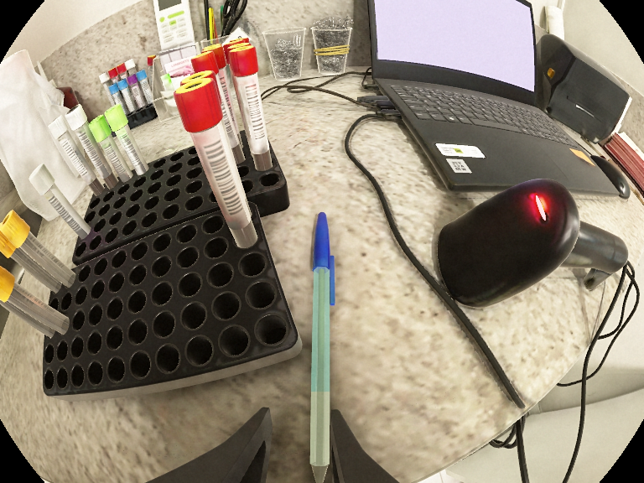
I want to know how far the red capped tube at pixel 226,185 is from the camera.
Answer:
9.8 centimeters
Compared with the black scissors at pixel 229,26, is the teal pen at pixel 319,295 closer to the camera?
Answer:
yes
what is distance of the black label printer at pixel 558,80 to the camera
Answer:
26.5 centimeters
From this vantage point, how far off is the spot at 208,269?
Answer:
12.4 centimeters
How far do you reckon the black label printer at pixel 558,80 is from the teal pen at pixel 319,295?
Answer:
59.8 centimeters
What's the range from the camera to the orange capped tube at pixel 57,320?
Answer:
8.9 centimeters
